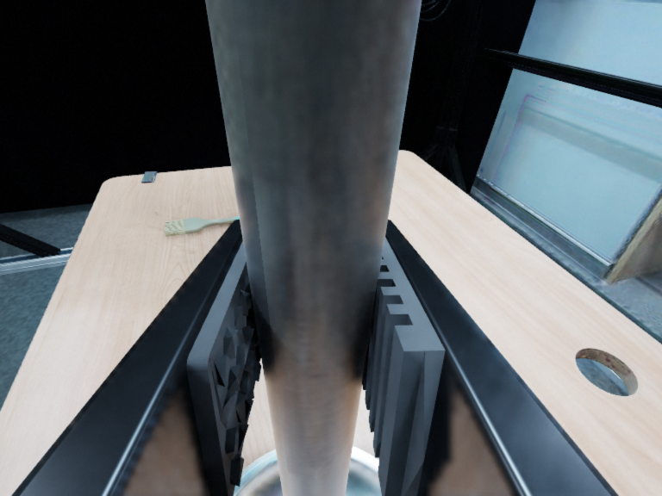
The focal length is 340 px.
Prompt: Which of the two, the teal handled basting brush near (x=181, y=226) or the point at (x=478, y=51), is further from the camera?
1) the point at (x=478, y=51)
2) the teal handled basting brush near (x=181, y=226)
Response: 1)

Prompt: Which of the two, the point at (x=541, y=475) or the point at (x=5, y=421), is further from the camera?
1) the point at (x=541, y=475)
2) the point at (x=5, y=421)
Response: 2)

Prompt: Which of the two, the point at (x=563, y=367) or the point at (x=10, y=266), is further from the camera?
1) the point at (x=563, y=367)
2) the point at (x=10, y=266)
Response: 2)

